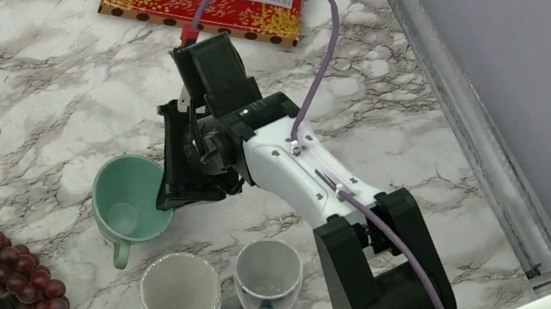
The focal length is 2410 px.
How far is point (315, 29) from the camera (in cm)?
268.1
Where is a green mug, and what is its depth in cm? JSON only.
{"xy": [125, 202], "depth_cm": 249.6}
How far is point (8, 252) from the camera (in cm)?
248.4
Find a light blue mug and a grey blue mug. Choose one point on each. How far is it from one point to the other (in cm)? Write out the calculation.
Light blue mug: pixel (184, 283), depth ≈ 246.9 cm
Grey blue mug: pixel (272, 259), depth ≈ 249.5 cm
Offset across the image ≈ 9.2 cm
Depth offset = 249.5 - 246.9 = 2.6 cm
Total distance = √(offset across the image² + depth offset²) = √(9.2² + 2.6²) = 9.6 cm
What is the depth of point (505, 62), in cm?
258.1
